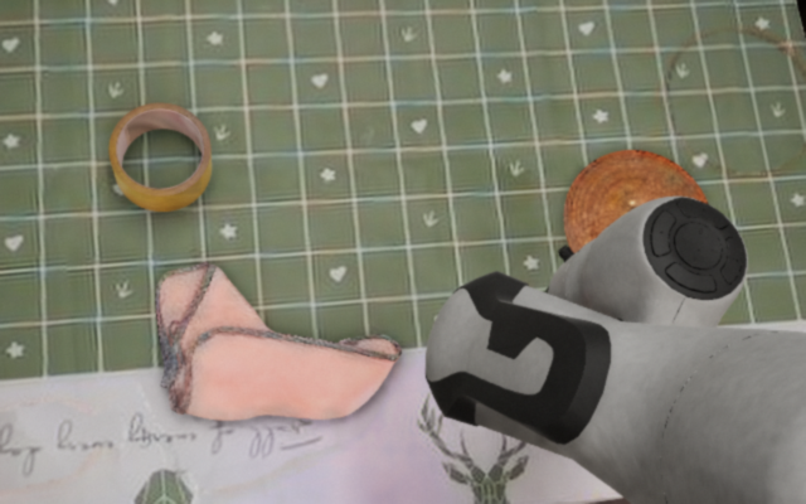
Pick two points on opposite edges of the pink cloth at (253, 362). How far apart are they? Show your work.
True size ≈ 19.8 cm
Edge pixels: (157, 323), (359, 406)
Size in pixels = √((359 - 157)² + (406 - 323)²) = 218 px
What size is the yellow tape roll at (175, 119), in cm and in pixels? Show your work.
True size ≈ 10.0 cm
Edge pixels: (159, 103), (159, 211)
Size in pixels = 211 - 103 = 108 px
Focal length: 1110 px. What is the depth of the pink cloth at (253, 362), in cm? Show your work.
Depth = focal length · true size / size in pixels = 1110 · 19.8 / 218 = 100.8 cm
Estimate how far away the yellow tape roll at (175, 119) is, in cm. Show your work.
Depth = focal length · true size / size in pixels = 1110 · 10.0 / 108 = 102.8 cm
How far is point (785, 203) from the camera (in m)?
1.142
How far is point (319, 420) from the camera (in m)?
1.013
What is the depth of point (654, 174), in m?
1.123
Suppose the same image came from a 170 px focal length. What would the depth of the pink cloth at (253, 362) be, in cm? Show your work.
Depth = focal length · true size / size in pixels = 170 · 19.8 / 218 = 15.4 cm
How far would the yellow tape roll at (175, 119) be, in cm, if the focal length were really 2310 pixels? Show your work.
Depth = focal length · true size / size in pixels = 2310 · 10.0 / 108 = 213.9 cm
